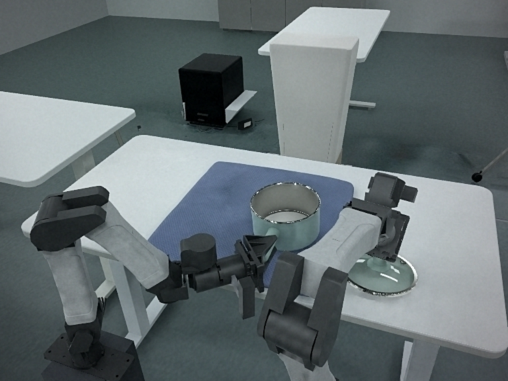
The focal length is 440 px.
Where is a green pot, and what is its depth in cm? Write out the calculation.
Location: (278, 204)
Endpoints: (253, 228), (320, 204)
Span in the image = √((320 − 253)² + (228 − 204)²) = 71 px
Actual span ≈ 17.4 cm
Depth = focal length × actual span / span in the image = 440 × 17.4 / 71 = 107.8 cm
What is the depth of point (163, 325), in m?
1.845
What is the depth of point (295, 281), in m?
0.574
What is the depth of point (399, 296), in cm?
95.1
